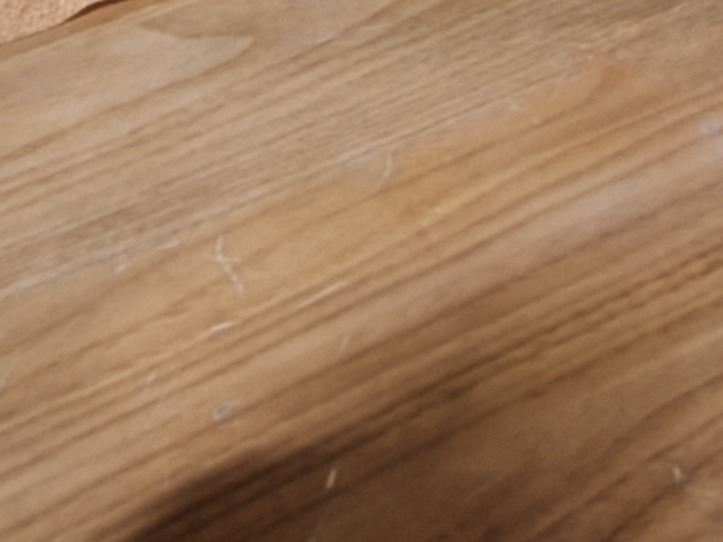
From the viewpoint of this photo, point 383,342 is twenty-two centimetres away.
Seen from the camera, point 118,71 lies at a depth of twenty-five centimetres.
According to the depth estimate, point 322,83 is twenty-five centimetres from the camera.
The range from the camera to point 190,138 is twenty-four centimetres.
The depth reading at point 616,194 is twenty-four centimetres.
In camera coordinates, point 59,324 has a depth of twenty-two centimetres.
